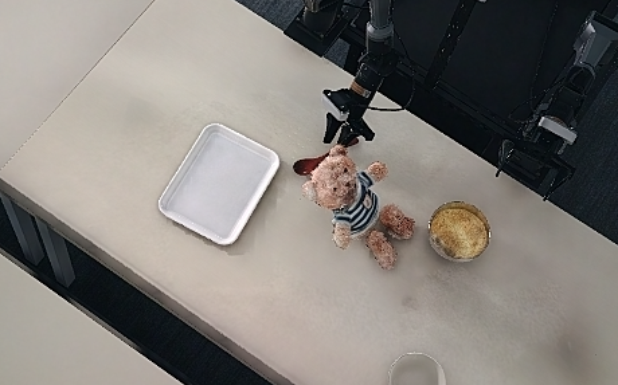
Has the yellow grain at column 468, row 230 got more than 3.9 meters of space between it and the camera? True or false?
=> False.
Distance of the white bowl at column 410, row 384 from the lens?
=> 2.2 meters.
What's the camera depth reading for the brown teddy bear at column 337, row 171?
=> 2.2 meters from the camera.
How far would I have to move to get from the white bowl at column 410, row 384 to the brown teddy bear at column 337, row 171 in a straight line?
=> Close to 0.5 meters.
At what distance from the camera does the white tray at column 221, row 157 appear?
=> 2.3 meters.
How far back from the lens is the point at column 183, row 294?
=> It's roughly 2.2 meters from the lens.
